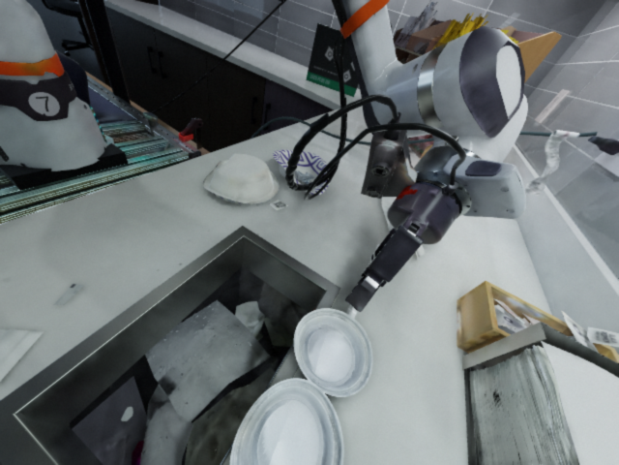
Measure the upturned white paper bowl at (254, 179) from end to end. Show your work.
Physical span ≈ 14.2 cm
Edges: (215, 166), (274, 195)
Span in the image = √((274 − 215)² + (195 − 166)²) = 66 px
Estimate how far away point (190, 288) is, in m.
0.29
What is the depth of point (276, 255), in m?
0.34
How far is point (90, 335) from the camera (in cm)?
21.5
